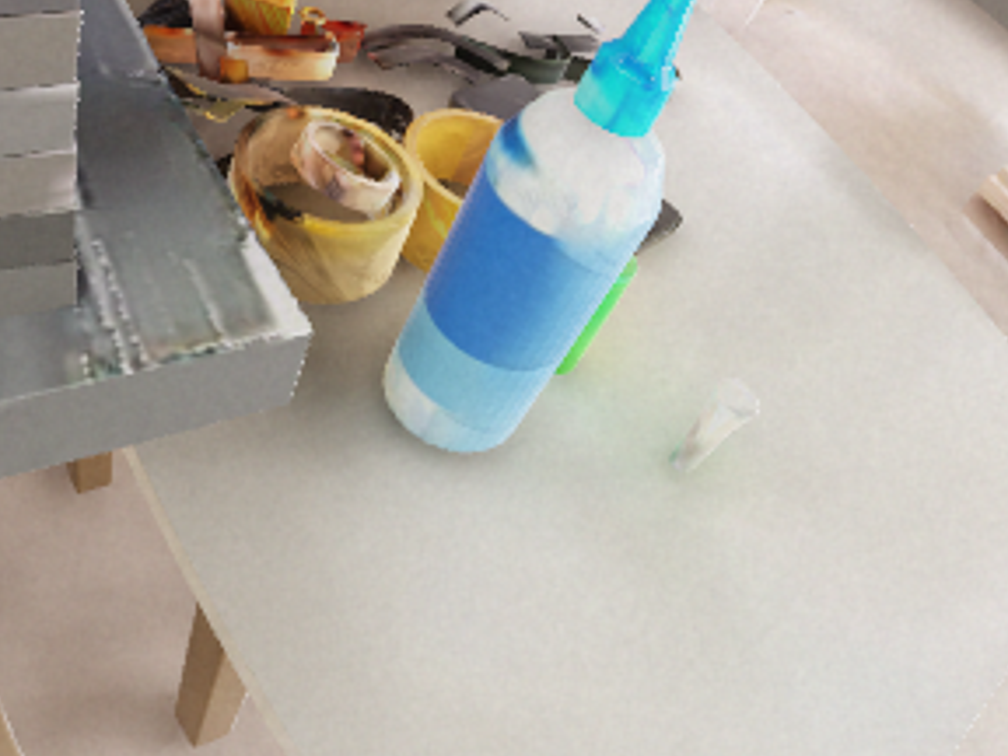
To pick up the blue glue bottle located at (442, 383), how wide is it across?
Close to 5.8 cm.

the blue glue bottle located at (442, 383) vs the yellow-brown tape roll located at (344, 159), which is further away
That's the yellow-brown tape roll.

